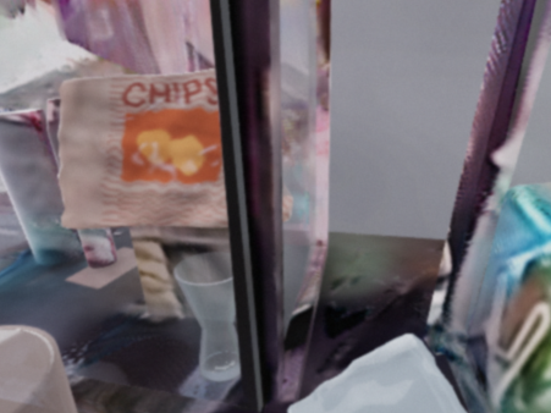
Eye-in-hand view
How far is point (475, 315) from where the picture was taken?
23.5 centimeters

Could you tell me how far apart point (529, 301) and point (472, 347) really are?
7.7 centimeters

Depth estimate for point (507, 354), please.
18.9 centimeters

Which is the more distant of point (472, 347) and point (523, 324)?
point (472, 347)

